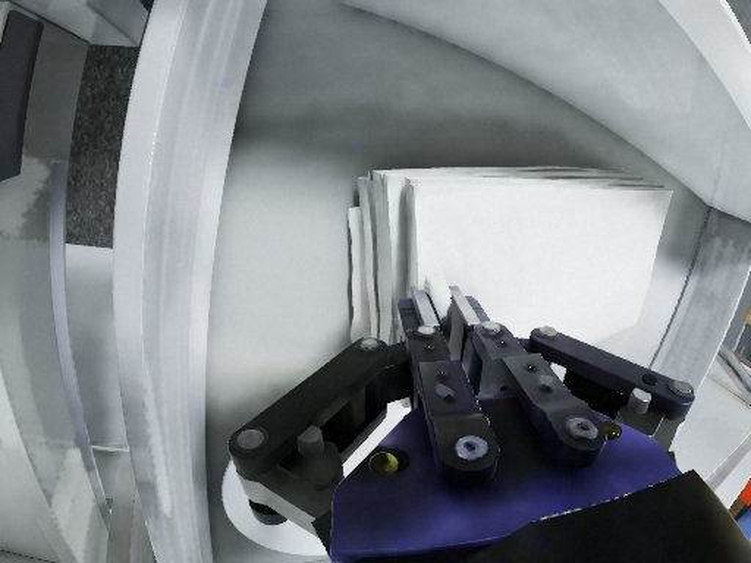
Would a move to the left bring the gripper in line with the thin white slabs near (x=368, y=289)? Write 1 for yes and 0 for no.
1
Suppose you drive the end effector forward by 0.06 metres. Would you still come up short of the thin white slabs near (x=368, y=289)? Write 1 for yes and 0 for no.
0
